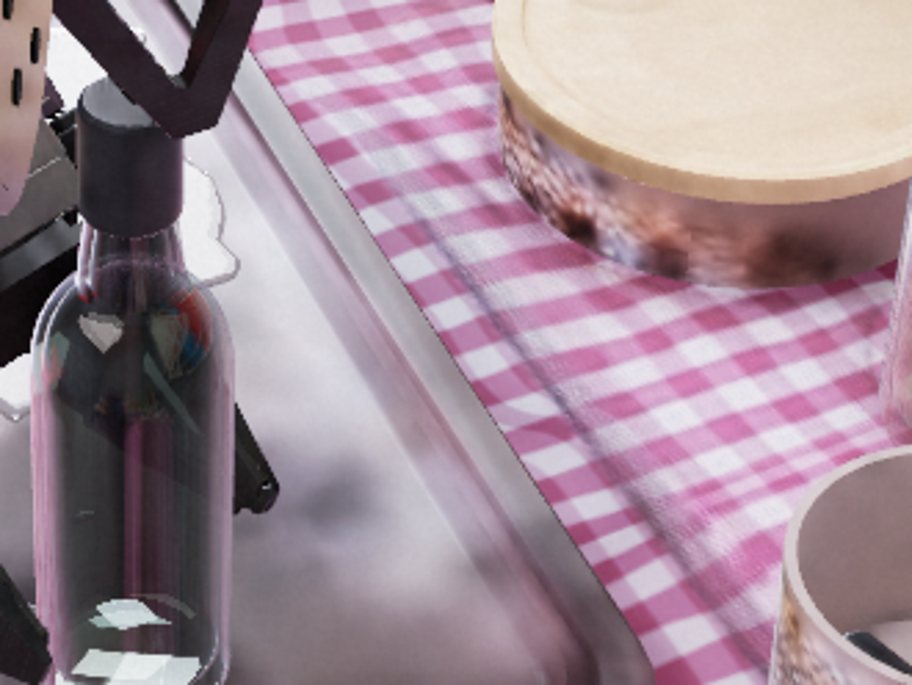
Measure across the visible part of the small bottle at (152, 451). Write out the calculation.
True span ≈ 4.9 cm
Edge pixels: (31, 451), (234, 451)
Span in the image = 234 − 31 = 203 px
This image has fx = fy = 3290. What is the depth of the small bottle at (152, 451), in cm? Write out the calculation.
Distance from the camera = focal length × true span ÷ span in the image = 3290 × 4.9 ÷ 203 = 79.4 cm
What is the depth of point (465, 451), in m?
0.92
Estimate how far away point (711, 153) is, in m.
0.98
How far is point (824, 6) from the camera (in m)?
1.05
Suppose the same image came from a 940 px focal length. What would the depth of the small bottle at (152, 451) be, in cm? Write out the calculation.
Distance from the camera = focal length × true span ÷ span in the image = 940 × 4.9 ÷ 203 = 22.7 cm
